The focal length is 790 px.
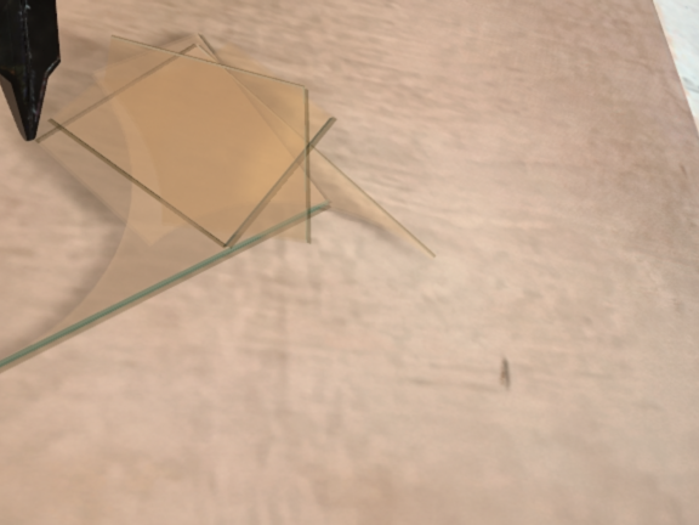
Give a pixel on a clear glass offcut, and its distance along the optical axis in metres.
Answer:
[204,162], 0.390 metres

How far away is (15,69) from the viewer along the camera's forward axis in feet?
0.930

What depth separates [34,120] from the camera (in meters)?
0.303

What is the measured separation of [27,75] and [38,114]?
0.018 m

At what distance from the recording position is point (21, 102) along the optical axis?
29.4cm

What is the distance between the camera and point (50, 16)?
28.2cm

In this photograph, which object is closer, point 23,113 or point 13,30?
point 13,30

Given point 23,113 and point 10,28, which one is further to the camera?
point 23,113

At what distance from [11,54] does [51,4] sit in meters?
0.023

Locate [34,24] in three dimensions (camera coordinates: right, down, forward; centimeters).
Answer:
(-11.3, -8.5, 28.0)

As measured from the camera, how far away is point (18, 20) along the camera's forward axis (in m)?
0.275

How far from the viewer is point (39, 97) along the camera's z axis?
298mm

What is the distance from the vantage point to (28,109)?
0.978 ft

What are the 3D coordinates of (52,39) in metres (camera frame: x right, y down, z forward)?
(-0.109, -0.082, 0.287)

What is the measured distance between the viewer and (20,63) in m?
0.283
